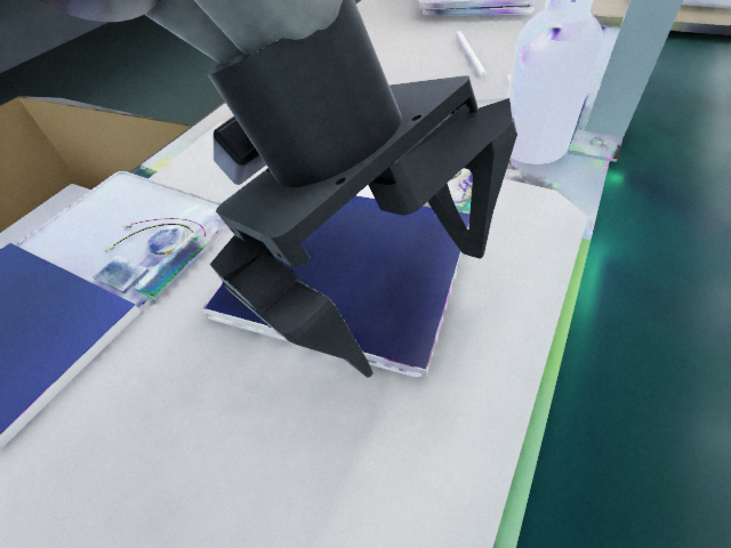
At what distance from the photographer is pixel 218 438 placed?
226mm

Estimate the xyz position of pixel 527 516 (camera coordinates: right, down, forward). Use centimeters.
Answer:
(7.8, 11.7, 20.3)

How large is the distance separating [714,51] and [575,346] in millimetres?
466

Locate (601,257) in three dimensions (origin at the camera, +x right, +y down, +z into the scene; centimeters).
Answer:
(17.0, -1.2, 30.3)

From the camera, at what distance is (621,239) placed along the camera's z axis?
31.3 centimetres

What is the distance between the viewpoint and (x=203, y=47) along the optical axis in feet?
0.48

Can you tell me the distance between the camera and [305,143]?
142 millimetres

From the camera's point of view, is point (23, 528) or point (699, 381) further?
point (699, 381)

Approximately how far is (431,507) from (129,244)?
28.8 centimetres

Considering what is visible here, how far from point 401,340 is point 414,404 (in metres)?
0.04

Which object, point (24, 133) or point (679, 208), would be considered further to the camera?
point (24, 133)

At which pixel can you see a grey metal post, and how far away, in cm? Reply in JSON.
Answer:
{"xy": [613, 112], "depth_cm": 36.7}

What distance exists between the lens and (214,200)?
35.5cm

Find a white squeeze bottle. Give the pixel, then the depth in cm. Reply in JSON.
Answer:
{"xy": [536, 80], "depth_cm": 31.5}

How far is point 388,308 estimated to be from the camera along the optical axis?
0.850 feet

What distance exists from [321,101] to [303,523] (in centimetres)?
18.3

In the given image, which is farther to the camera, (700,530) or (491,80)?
(491,80)

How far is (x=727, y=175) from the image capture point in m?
0.35

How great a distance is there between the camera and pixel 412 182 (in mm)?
157
